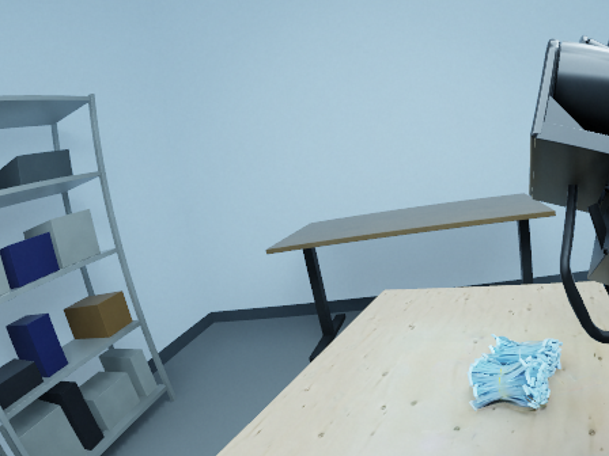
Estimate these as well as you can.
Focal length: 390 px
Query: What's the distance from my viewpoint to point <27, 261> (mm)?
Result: 1465 mm.
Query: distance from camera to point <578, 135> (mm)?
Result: 154 mm.
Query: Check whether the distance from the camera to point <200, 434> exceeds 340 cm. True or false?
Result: False.
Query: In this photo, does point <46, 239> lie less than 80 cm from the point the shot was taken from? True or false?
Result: False.
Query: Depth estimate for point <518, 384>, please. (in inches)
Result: 15.8 in.
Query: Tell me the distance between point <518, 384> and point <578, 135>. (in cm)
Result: 37.2 cm.
